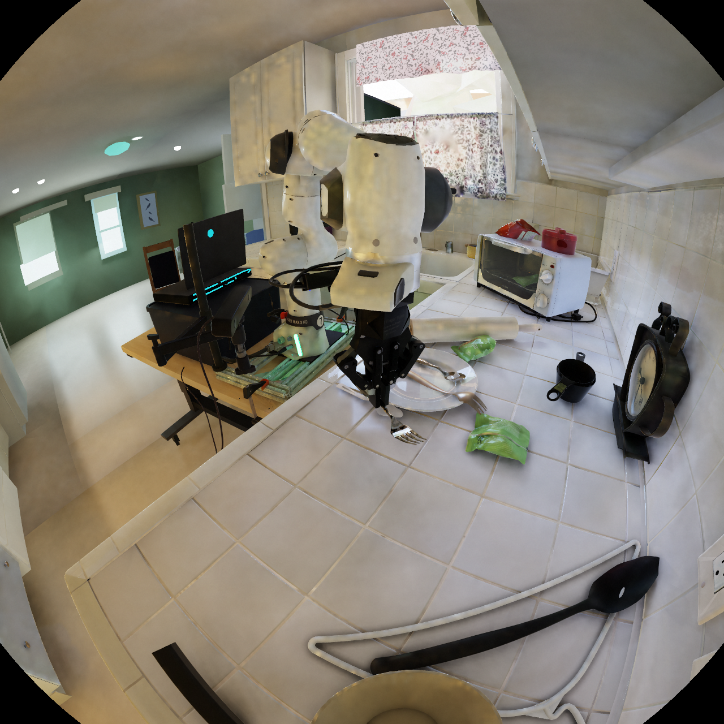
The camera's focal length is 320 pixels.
The cabinet door at [259, 175] and the white clothes hanger at [352, 637]: which one is nearer to the camera?
[a] the cabinet door [b] the white clothes hanger
-> b
Find out if the white toaster oven at [522, 272] is farther than 180cm from the camera
[a] No [b] Yes
-> a
Tell me which of the wooden rolling pin at [483, 326] and the metal fork at [399, 432] is more distant from the lens.
[a] the metal fork [b] the wooden rolling pin
-> b
Estimate the camera's range to the black serving spoon at [637, 570].
[a] 94.7cm [b] 20.9cm [c] 44.5cm [d] 9.8cm
-> b
How far is the black clock at [659, 383] located from the laptop at [215, 263]?
[a] 144.2cm [b] 300.8cm
-> a
How much greater is the camera distance to the spot at pixel [267, 468] than to the spot at pixel [593, 113]?
[a] 20.7cm [b] 43.1cm
-> a
How far is the spot at pixel [531, 406] from me, looking through this camera?
[a] 51.7cm [b] 9.1cm [c] 16.3cm [d] 29.0cm
-> a
